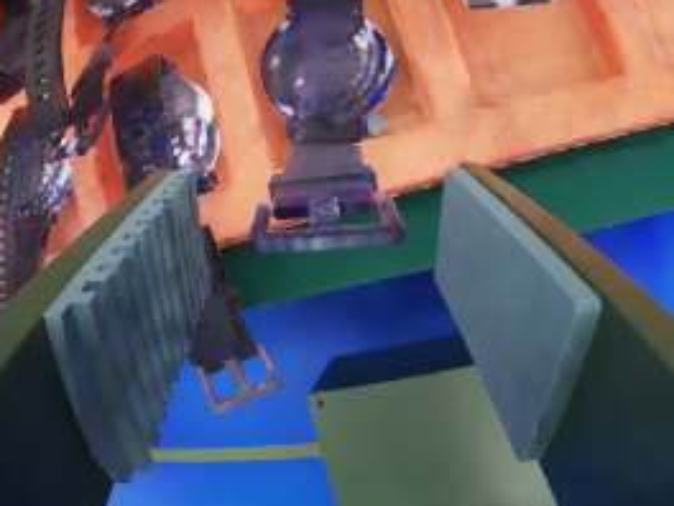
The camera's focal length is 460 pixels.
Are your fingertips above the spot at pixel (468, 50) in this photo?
no
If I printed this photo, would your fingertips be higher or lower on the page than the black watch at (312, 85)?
lower
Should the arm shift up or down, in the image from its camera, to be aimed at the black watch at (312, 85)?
up
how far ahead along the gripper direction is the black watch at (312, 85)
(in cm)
7.4 cm
